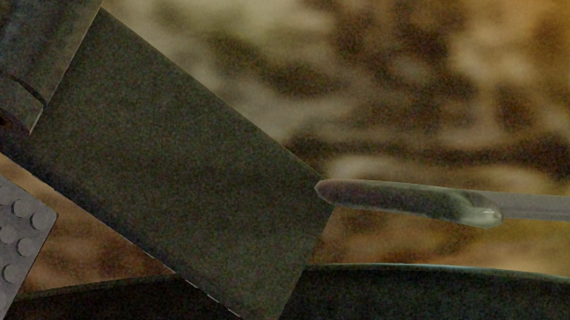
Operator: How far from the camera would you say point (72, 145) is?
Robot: about 47.8 cm
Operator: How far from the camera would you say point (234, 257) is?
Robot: about 49.4 cm
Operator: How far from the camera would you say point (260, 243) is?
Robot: about 49.6 cm
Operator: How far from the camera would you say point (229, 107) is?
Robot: about 49.3 cm
